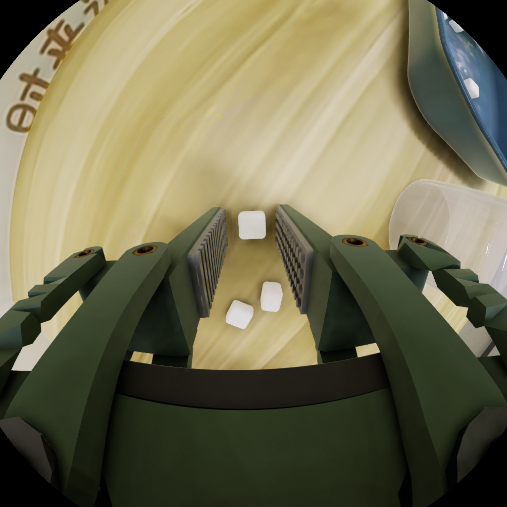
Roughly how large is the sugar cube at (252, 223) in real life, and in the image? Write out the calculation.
Real size ≈ 1.7 cm
Edges: (252, 210), (252, 239)
Size in pixels = 239 - 210 = 29 px
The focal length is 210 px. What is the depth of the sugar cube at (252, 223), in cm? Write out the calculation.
Depth = focal length × real size / size in pixels = 210 × 1.7 / 29 = 12.3 cm
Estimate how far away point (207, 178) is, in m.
0.126
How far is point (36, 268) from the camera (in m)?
0.146
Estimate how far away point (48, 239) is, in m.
0.137
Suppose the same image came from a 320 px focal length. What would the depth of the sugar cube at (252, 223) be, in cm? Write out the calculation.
Depth = focal length × real size / size in pixels = 320 × 1.7 / 29 = 18.8 cm
